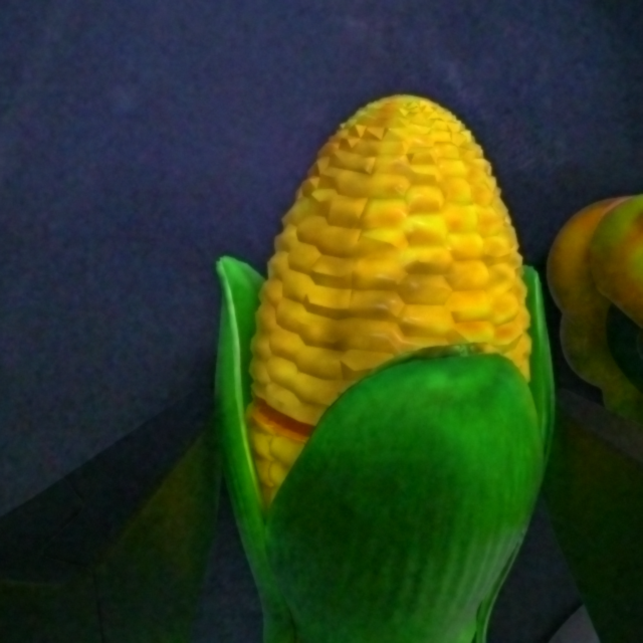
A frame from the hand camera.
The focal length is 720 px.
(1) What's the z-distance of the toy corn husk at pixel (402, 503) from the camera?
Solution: 2.9 in
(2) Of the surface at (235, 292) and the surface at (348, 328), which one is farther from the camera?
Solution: the surface at (235, 292)
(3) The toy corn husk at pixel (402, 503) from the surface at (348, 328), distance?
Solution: 0.8 in
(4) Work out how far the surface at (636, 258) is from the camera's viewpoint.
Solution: 4.3 in
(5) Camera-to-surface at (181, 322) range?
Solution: 5.4 in
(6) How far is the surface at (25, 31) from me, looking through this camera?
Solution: 5.0 in
